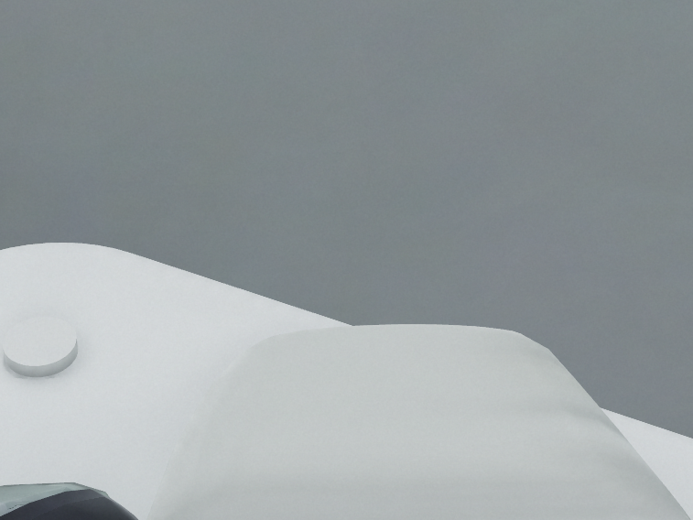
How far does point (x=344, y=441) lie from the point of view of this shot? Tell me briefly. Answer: About 140 mm.
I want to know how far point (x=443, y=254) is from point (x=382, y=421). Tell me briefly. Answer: My estimate is 288 mm.
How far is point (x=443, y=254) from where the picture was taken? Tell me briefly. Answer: Depth: 435 mm.
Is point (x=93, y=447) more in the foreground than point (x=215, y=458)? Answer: no
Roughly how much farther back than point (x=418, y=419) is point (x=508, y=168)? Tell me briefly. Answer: Roughly 322 mm.
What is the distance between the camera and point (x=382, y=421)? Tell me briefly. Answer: I'd say 149 mm.
